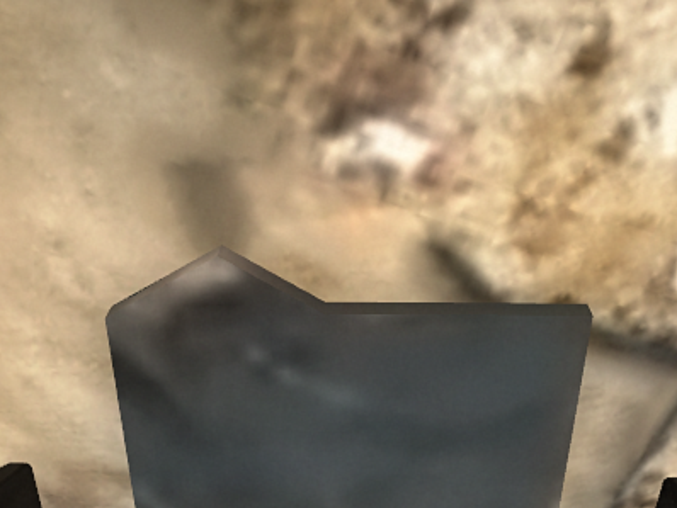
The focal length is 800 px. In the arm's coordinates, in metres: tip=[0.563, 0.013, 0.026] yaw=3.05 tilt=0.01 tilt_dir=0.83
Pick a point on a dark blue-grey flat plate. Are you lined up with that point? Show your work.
Dark blue-grey flat plate: pixel (373, 410)
Spot straight below the gripper: (352, 438)
Offset right in the image ≈ 0.003 m
Offset up in the image ≈ 0.005 m
Image right, in the arm's axes = (cos(yaw), sin(yaw)) = (cos(3.05), sin(3.05)) = (-0.996, 0.091)
Image up, in the arm's axes = (-sin(yaw), cos(yaw)) = (-0.091, -0.996)
Move = offset right · image right + offset up · image up = 0.003 · (-0.996, 0.091) + 0.005 · (-0.091, -0.996) = (-0.003, -0.005) m
Target = tip + move = (0.563, 0.013) + (-0.003, -0.005) = (0.560, 0.008) m
Distance to move = √((-0.003)² + (-0.005)²) = 0.006 m
Lined up (within 0.02 m)? 0.006 < 0.02, so yes
